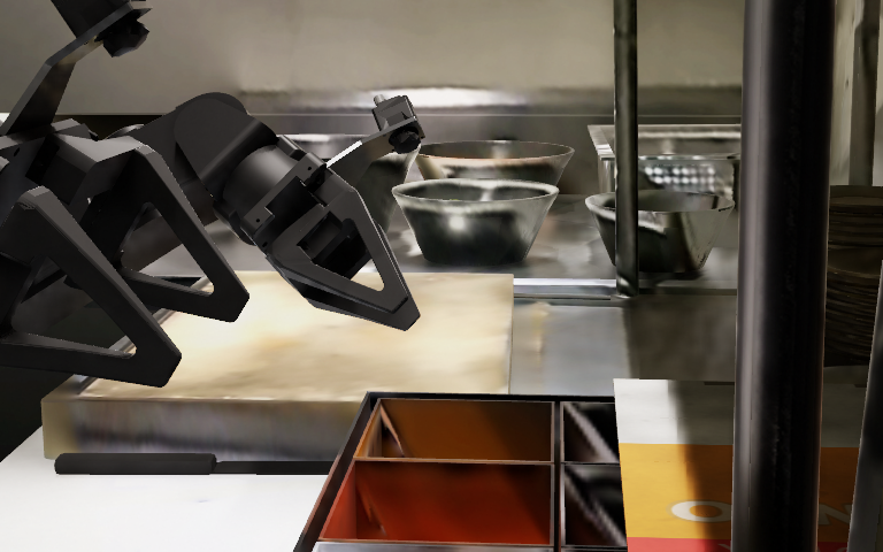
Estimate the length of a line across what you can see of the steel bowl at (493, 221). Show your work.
Physical size: about 15.7 cm
Opposite edges: (408, 222), (542, 222)
Apparent size = 542 - 408 = 134 px
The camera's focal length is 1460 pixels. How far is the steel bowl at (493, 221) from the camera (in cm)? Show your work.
Depth = focal length * physical size / apparent size = 1460 * 15.7 / 134 = 171.1 cm
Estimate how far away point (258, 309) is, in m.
1.276
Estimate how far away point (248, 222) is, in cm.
89.0
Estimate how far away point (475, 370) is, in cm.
107.5
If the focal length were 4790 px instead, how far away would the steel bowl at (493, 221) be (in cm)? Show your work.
Depth = focal length * physical size / apparent size = 4790 * 15.7 / 134 = 561.2 cm
